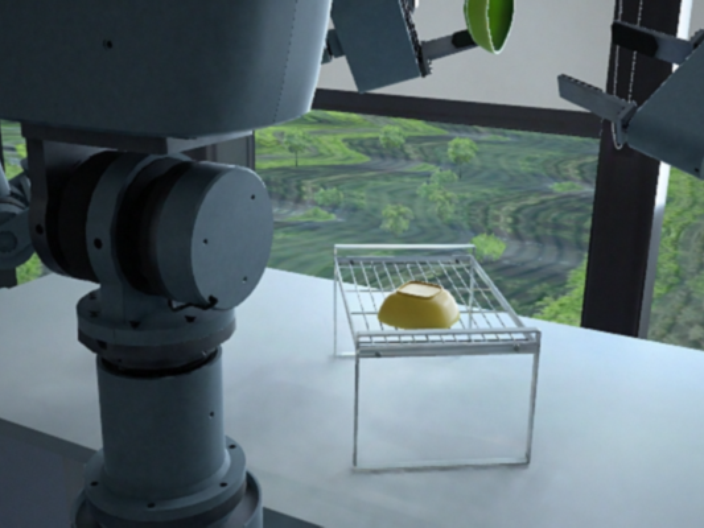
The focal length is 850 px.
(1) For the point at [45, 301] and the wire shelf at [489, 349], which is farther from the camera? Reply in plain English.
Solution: The more distant is the point at [45, 301].
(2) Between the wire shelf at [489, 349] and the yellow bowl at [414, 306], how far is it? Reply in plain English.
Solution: Around 10.3 cm, point to point.
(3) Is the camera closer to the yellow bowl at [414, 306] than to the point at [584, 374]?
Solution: Yes
